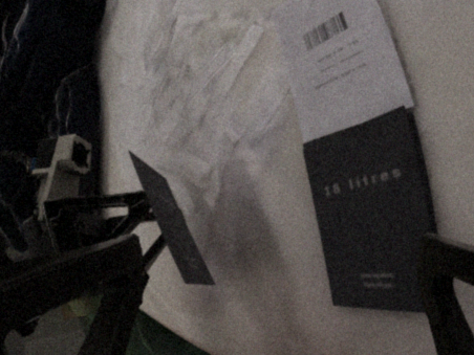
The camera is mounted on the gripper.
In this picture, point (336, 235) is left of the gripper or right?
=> The answer is right.
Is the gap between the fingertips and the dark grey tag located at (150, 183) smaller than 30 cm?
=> yes
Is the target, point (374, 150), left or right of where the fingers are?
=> I'm going with right.
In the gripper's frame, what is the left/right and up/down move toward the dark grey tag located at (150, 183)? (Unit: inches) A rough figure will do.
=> Shift 4 in left and 1 in down.
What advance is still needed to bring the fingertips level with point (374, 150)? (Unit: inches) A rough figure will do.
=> Estimated 3 in.
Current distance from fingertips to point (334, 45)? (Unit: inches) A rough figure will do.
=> 5 in away.
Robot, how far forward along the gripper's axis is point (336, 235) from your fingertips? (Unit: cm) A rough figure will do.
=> Around 8 cm to go.
